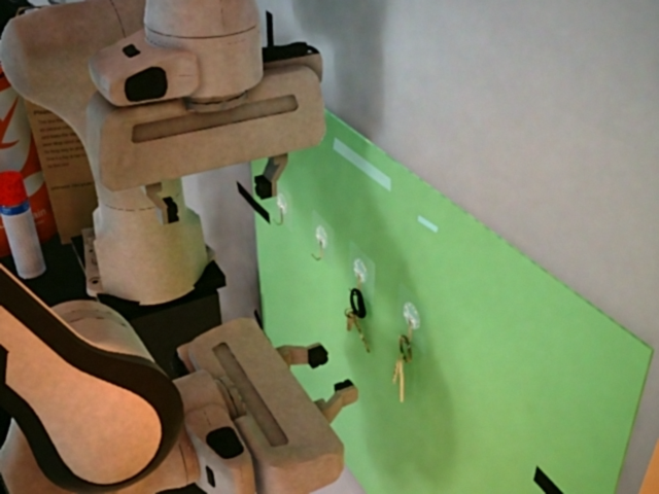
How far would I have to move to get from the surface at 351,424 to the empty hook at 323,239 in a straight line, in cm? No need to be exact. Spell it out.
Twenty-five centimetres.
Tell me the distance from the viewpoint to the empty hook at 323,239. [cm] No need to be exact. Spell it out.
Eighty-five centimetres.
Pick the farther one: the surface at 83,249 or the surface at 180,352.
The surface at 83,249.
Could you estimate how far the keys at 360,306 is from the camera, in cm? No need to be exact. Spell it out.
Seventy-nine centimetres.
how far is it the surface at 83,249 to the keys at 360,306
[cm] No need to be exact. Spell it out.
Fifty-two centimetres.
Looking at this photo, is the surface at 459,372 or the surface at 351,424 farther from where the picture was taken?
The surface at 351,424.
